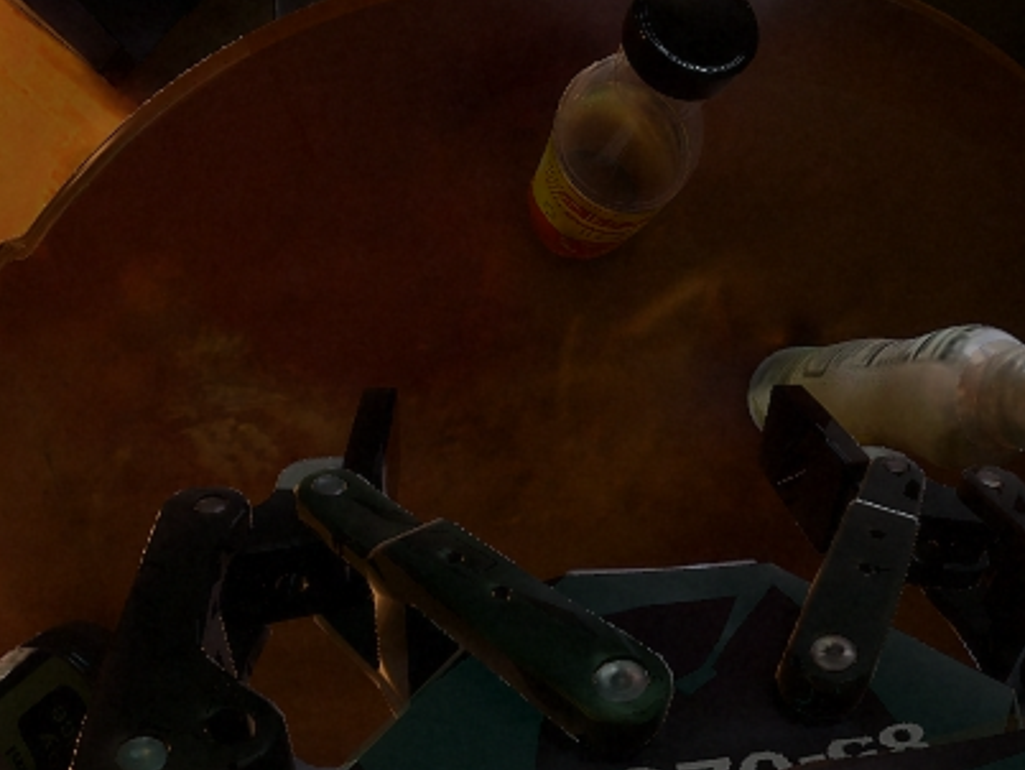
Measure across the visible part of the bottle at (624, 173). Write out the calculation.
Real span ≈ 5.0 cm
Endpoints: (553, 126), (667, 201)
Apparent span = sqrt((667 - 553)^2 + (201 - 126)^2) = 136 px
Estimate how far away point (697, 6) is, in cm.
17.2
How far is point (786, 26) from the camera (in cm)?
38.5
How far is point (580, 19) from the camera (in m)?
0.383
